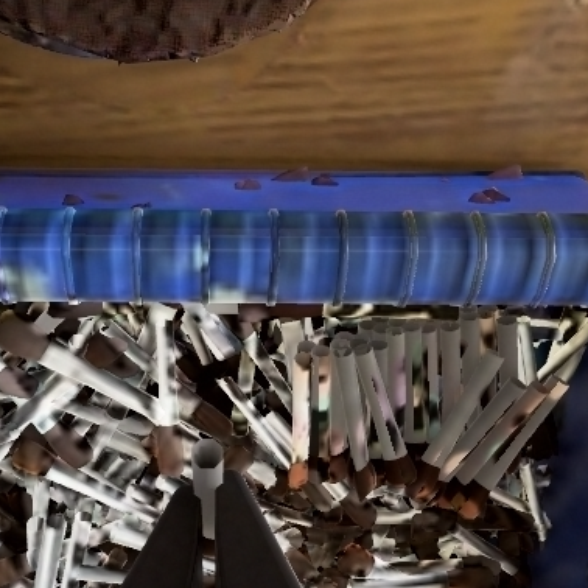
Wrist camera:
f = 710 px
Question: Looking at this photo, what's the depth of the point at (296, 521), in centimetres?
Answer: 16.3 cm

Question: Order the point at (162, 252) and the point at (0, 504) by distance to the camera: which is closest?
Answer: the point at (162, 252)

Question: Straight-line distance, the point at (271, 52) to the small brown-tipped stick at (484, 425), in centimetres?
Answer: 8.6 cm

